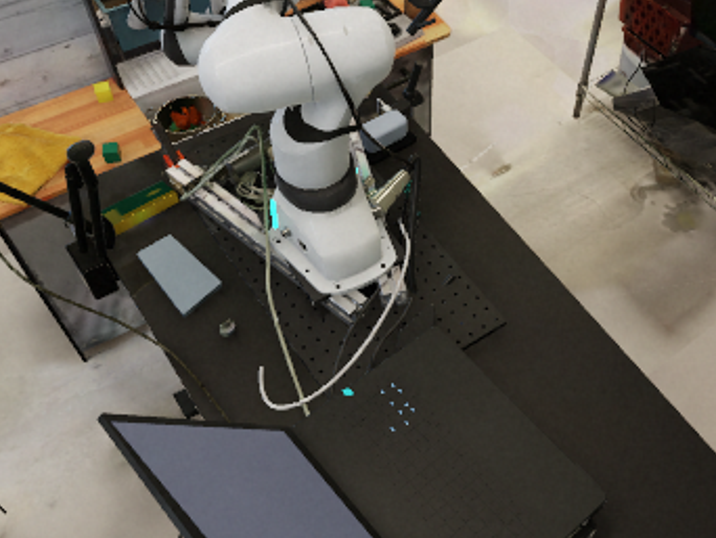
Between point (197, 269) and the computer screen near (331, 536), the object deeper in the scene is point (197, 269).
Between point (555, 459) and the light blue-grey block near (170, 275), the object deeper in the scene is the light blue-grey block near (170, 275).
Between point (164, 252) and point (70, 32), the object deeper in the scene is point (70, 32).
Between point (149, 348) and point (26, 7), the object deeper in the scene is point (149, 348).
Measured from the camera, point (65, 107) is one hundred eighty-seven centimetres away.
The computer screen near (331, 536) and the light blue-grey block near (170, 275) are sixty centimetres apart.
